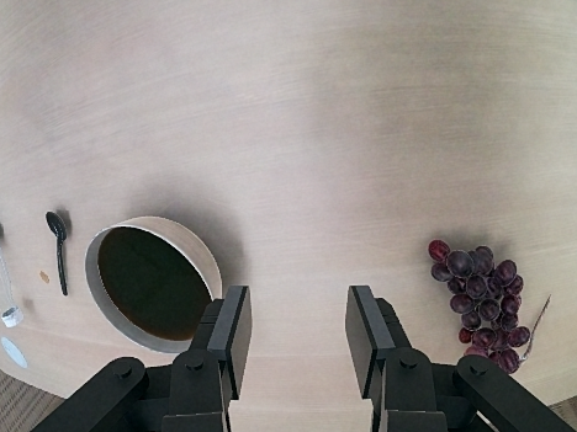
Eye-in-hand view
Input: Need the closer of the spot at (371, 92) and the spot at (75, 197) to the camera.
Output: spot at (371, 92)
Input: Distance of the black spoon seen at (57, 229) from the lens? (Unit: centimetres) Just the number.
Output: 27.9
Input: What distance is the spot at (335, 271) from the camera at? (Unit: centimetres) Just the number.
Output: 25.1
